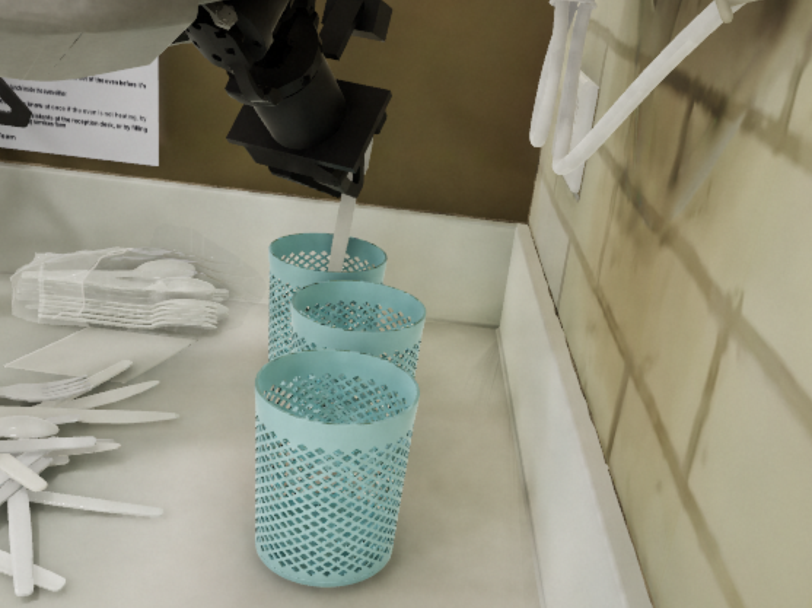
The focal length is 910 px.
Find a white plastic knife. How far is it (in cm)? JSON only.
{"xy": [82, 403], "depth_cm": 66.3}
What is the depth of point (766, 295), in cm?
29.8
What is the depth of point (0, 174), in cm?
82.6
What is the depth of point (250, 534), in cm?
55.3
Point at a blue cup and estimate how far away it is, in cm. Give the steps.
Location: (302, 541)
Edges: (337, 350), (337, 586)
Size in pixels = 586 - 350 = 236 px
Actual size ≈ 13.8 cm
Depth = focal length · actual size / size in pixels = 910 · 13.8 / 236 = 53.2 cm
